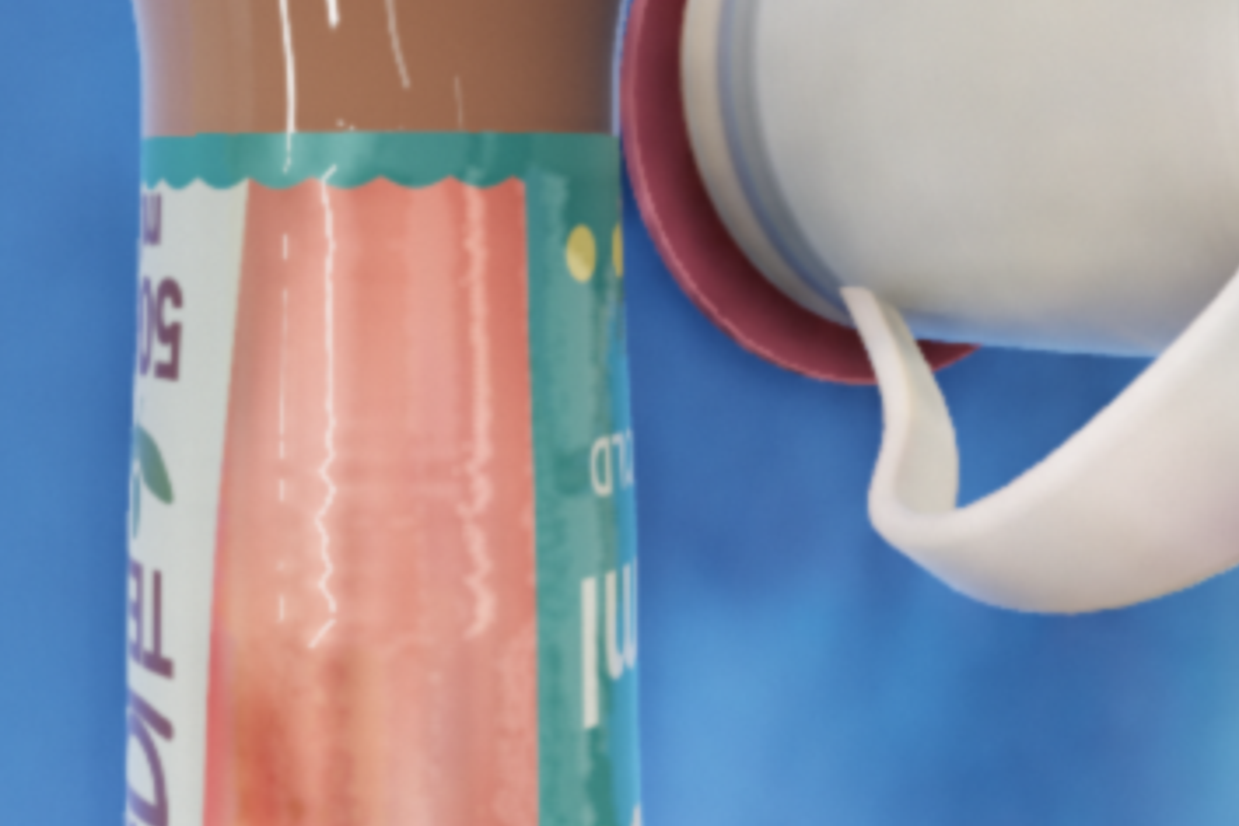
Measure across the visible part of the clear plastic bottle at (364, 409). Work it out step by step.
Actual size ≈ 5.8 cm
Edges: (133, 409), (629, 409)
Size in the image = 629 - 133 = 496 px
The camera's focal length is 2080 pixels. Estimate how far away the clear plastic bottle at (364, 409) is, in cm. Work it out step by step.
Depth = focal length * actual size / size in the image = 2080 * 5.8 / 496 = 24.3 cm
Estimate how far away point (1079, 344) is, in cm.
26.7
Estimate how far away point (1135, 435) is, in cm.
21.2
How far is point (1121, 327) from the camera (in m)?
0.251
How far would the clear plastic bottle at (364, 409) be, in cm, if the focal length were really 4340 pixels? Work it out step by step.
Depth = focal length * actual size / size in the image = 4340 * 5.8 / 496 = 50.8 cm
